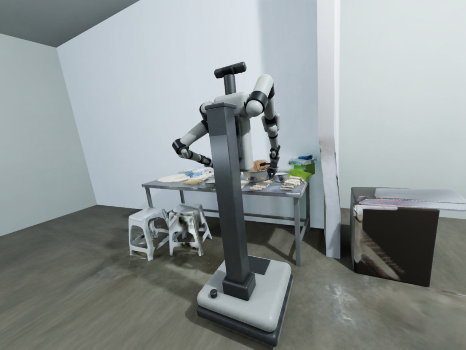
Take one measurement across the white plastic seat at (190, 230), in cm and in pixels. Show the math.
True size ≈ 41.6 cm
Edges: (190, 203), (190, 246)
Size in the image = 246 - 203 = 43 px
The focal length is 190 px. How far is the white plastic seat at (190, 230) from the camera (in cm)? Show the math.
Distance = focal length * true size / size in the image = 190 * 41.6 / 43 = 183.8 cm
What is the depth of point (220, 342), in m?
1.047
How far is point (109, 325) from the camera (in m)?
1.215
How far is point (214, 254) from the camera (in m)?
1.832
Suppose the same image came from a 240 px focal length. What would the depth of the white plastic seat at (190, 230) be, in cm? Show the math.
Distance = focal length * true size / size in the image = 240 * 41.6 / 43 = 232.2 cm
